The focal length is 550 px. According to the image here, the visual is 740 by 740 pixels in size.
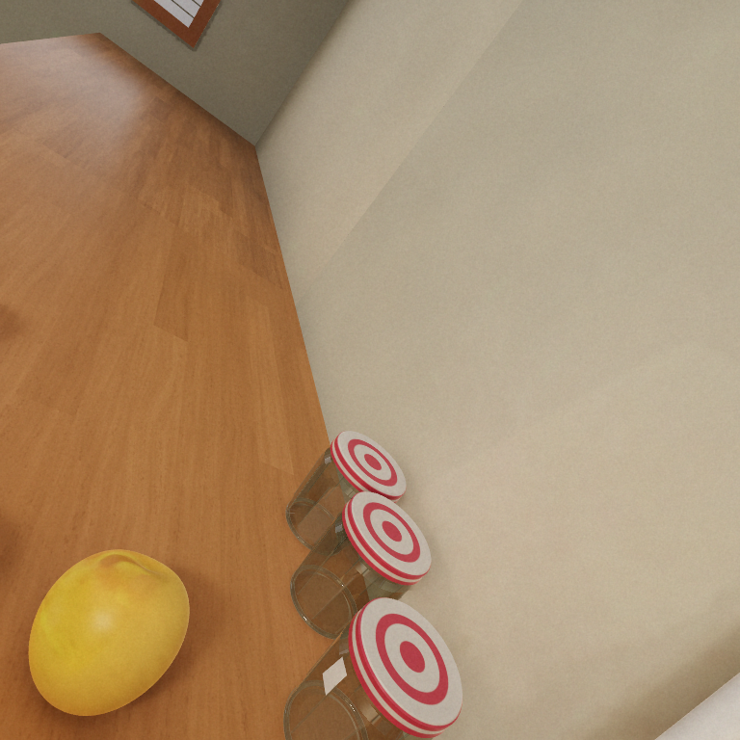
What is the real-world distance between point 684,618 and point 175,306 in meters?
0.68

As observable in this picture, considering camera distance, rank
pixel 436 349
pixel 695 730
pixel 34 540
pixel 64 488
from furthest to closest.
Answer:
1. pixel 436 349
2. pixel 64 488
3. pixel 34 540
4. pixel 695 730

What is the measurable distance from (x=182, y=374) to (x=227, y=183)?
1.08 meters

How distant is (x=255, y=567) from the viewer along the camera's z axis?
48.6 cm

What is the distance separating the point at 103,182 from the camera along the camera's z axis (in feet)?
3.15

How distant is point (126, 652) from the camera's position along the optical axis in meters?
0.28

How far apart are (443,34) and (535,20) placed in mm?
363

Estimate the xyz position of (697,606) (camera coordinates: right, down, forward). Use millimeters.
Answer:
(194, 140, 326)

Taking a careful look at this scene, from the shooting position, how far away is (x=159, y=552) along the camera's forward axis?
43.1cm

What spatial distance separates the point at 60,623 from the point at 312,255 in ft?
3.17

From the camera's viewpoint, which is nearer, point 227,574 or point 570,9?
point 227,574

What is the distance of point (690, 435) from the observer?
0.38 meters

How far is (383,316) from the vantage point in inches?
31.46

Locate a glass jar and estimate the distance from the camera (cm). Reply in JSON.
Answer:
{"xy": [350, 552], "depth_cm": 44.6}

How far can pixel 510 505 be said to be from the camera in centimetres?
46.7

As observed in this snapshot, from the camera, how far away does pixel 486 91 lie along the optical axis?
0.87m

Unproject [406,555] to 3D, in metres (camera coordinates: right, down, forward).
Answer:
(0.030, 0.155, 0.459)

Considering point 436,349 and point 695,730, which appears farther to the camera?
point 436,349
